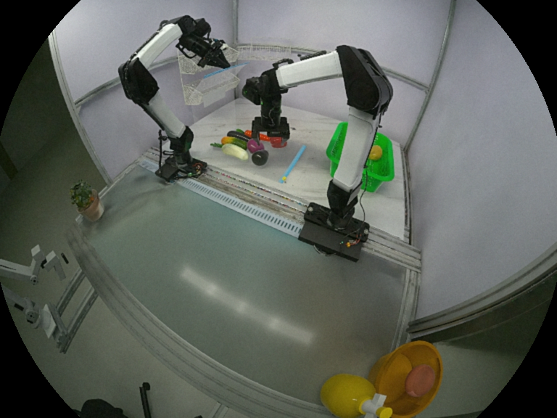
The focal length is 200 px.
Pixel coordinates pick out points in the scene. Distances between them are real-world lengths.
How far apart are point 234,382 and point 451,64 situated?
1.294 metres

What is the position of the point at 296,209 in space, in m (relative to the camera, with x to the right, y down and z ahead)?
(0.058, 0.001, 0.619)

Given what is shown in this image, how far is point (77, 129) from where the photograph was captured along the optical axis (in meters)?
0.409

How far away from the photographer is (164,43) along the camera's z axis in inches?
13.95

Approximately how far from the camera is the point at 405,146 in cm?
95.9

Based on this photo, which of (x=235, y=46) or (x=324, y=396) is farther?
(x=235, y=46)

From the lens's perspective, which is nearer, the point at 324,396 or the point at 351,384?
the point at 351,384

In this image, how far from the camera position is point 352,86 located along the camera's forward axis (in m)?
0.279

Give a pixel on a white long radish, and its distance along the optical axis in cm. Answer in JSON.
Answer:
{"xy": [241, 155], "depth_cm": 71.6}

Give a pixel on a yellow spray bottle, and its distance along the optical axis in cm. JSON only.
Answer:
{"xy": [346, 403], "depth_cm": 20.7}

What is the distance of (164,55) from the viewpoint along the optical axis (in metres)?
0.613

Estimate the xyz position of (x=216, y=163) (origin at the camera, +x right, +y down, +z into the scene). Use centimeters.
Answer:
(-24.4, -17.8, 74.0)

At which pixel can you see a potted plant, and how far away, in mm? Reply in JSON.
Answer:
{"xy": [96, 207], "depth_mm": 506}

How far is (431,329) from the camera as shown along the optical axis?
299 millimetres

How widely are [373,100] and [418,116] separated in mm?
881

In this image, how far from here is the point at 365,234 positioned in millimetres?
539

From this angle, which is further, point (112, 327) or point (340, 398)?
point (112, 327)

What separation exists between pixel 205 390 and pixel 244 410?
9.5 cm

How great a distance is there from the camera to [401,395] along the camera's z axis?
26.2cm

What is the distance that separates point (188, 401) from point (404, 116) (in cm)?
204.2
